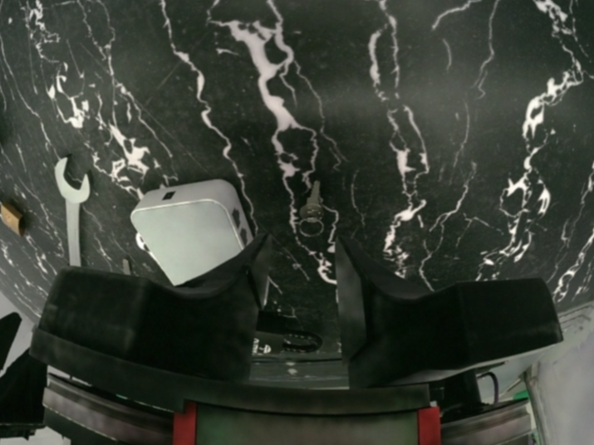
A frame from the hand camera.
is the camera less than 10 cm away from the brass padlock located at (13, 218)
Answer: no
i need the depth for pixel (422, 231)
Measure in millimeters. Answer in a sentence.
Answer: In camera coordinates, pixel (422, 231) has a depth of 181 mm.
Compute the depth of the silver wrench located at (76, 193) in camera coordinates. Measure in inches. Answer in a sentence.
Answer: In this image, the depth of the silver wrench located at (76, 193) is roughly 6.7 in.
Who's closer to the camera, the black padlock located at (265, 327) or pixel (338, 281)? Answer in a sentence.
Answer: Checking the black padlock located at (265, 327) against pixel (338, 281), the one with less depth is pixel (338, 281).
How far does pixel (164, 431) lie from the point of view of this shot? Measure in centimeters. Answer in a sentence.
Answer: Relative to the camera, pixel (164, 431) sits at a depth of 2.9 cm.
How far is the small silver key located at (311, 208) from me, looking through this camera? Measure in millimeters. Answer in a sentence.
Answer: The z-distance from the camera to the small silver key located at (311, 208) is 172 mm.
